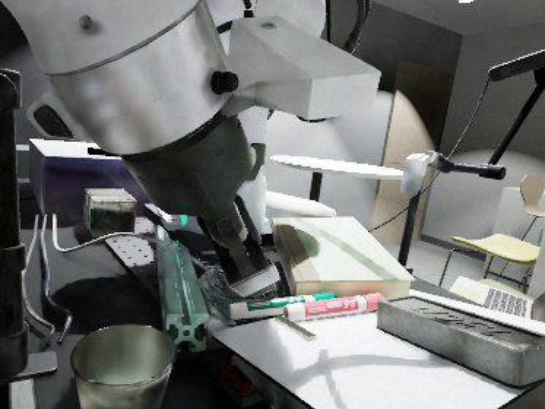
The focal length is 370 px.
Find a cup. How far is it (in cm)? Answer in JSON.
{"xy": [114, 400], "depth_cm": 22.6}
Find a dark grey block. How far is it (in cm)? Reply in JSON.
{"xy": [493, 338], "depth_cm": 26.2}
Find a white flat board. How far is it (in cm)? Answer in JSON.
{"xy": [338, 379], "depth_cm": 26.2}
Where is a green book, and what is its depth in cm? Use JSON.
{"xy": [313, 256], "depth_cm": 47.6}
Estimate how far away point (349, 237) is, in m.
0.537
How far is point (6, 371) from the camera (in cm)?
29.6
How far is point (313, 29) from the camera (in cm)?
53.9
